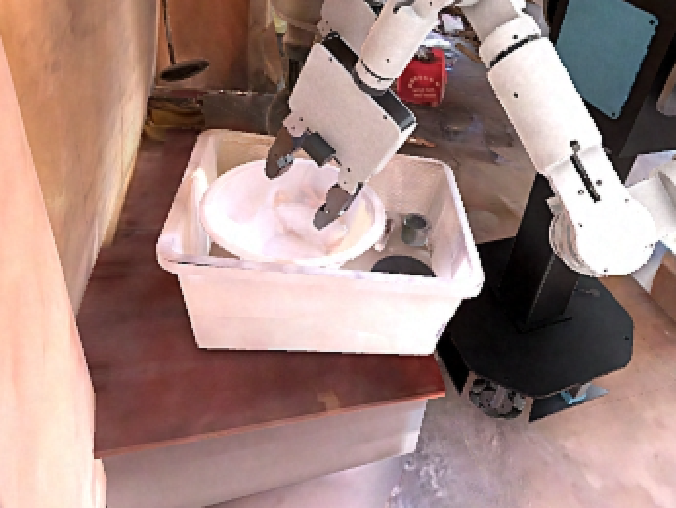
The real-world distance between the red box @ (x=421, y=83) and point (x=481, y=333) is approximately 181.5 centimeters.
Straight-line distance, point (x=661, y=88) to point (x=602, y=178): 39.4 centimeters.
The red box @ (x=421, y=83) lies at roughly 263.3 centimeters from the camera.
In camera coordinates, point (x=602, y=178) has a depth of 46.6 centimeters.
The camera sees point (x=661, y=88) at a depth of 70.8 centimeters.
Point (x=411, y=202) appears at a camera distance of 124.7 centimeters.
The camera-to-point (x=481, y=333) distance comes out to 121.8 centimeters.
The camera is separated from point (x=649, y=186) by 50.7 centimeters.
